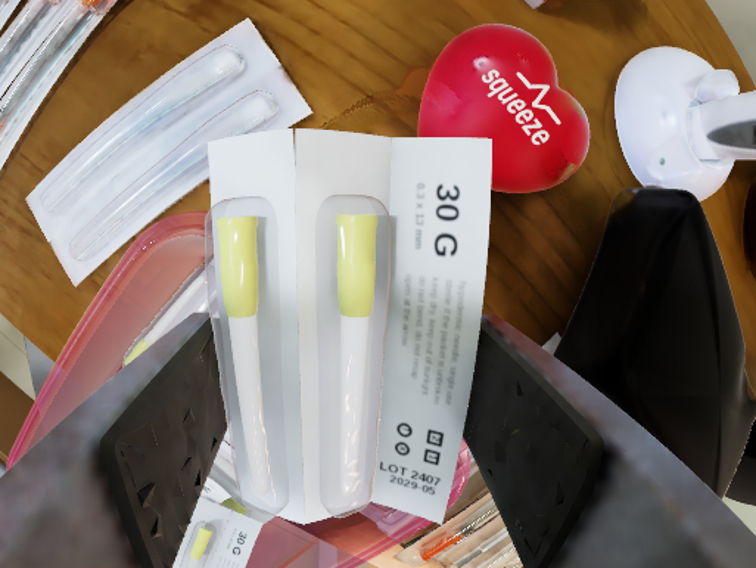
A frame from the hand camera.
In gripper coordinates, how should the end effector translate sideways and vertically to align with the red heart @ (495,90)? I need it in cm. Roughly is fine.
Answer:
5 cm to the right / 8 cm up
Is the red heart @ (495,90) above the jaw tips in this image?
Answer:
yes
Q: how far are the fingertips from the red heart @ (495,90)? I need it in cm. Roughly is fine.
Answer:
around 11 cm
